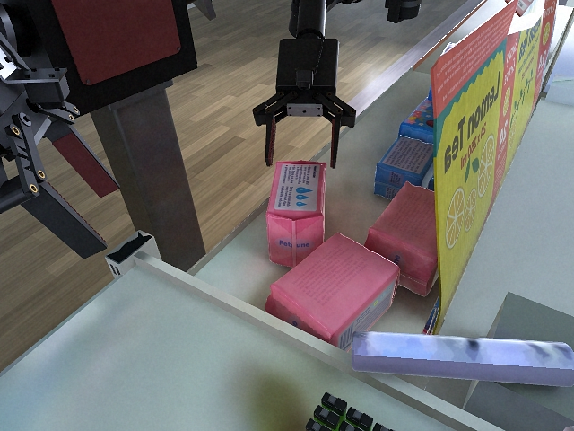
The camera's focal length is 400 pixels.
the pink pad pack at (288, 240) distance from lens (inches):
22
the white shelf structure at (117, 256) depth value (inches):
21
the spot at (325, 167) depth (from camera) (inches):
24
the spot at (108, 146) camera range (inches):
39
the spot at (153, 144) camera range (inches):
38
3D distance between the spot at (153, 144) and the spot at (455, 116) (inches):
29
